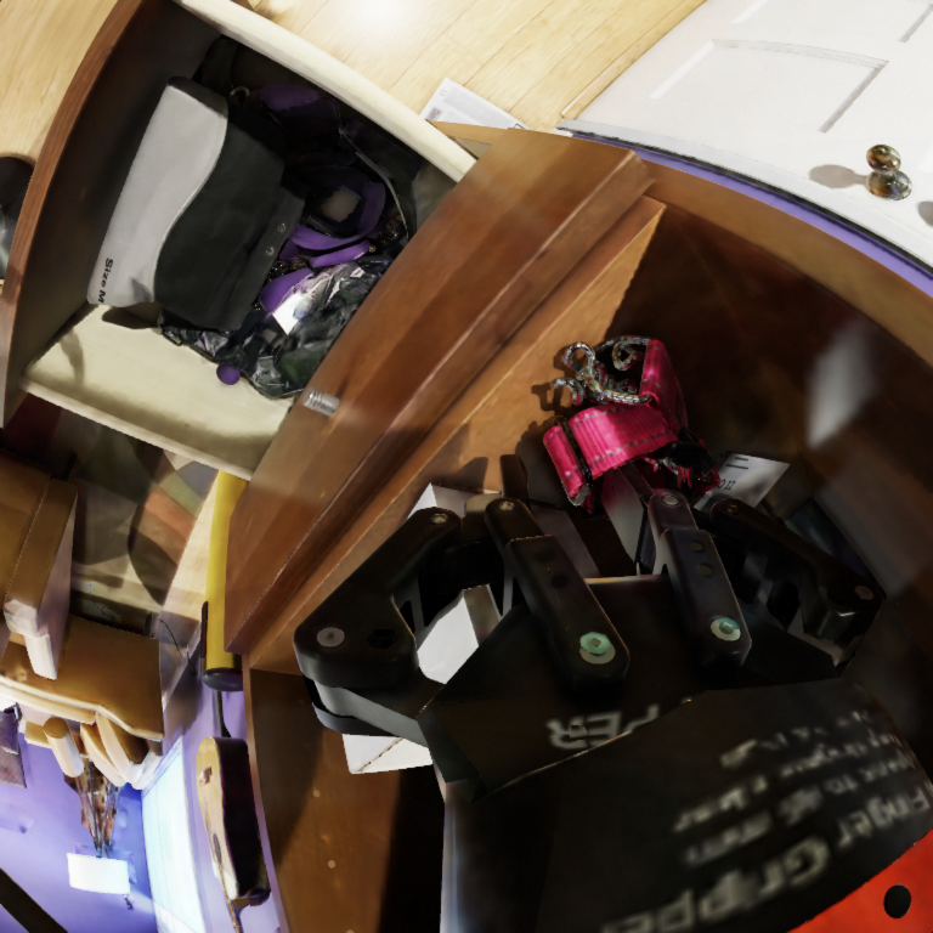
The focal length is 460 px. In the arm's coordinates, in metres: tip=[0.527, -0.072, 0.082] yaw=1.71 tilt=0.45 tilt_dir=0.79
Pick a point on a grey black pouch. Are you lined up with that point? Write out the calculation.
Grey black pouch: at (221, 198)
Where the gripper would land: (553, 463)
Error right in the picture ≈ -0.149 m
Error up in the picture ≈ 0.080 m
Picture right, in the arm's axes = (cos(yaw), sin(yaw)) = (cos(1.71), sin(1.71)) = (-0.139, 0.990)
Picture up, in the arm's axes = (-sin(yaw), cos(yaw)) = (-0.990, -0.139)
Move = error right · picture right + error up · picture up = -0.149 · (-0.139, 0.990) + 0.080 · (-0.990, -0.139) = (-0.058, -0.159) m
New position = tip + move = (0.527, -0.072) + (-0.058, -0.159) = (0.469, -0.231) m
Length of the move = √((-0.058)² + (-0.159)²) = 0.169 m
Lined up (within 0.02 m)? 0.169 ≥ 0.02, so no
